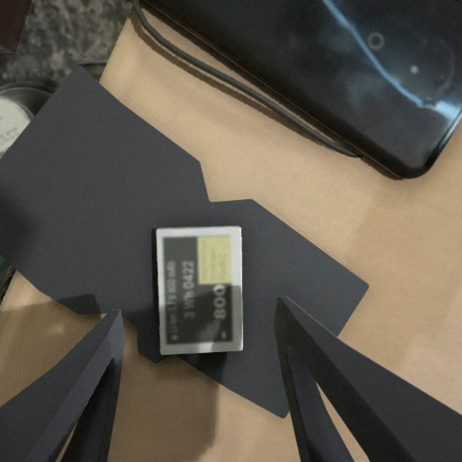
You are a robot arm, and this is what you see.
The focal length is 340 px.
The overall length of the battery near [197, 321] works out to 5 centimeters.
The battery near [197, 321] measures 3 centimeters across.
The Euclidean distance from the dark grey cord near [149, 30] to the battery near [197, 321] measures 11 centimeters.
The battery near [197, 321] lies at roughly 13 centimeters from the camera.
